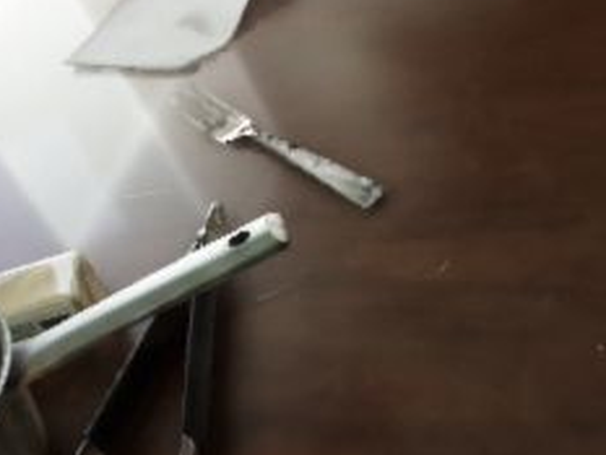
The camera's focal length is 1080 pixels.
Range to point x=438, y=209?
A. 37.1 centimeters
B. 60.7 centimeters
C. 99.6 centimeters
B. 60.7 centimeters
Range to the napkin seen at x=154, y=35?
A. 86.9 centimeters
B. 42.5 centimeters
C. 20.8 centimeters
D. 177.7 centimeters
A. 86.9 centimeters
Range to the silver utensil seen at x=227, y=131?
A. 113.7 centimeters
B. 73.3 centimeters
B. 73.3 centimeters
